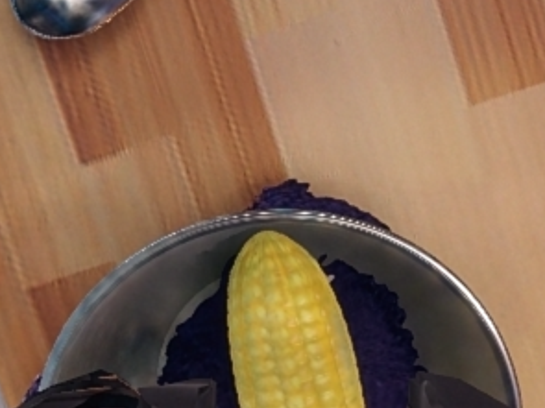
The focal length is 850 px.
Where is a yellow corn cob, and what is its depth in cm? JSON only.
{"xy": [278, 360], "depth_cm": 21.4}
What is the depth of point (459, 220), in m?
0.259
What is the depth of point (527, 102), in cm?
25.5
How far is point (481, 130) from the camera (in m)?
0.256
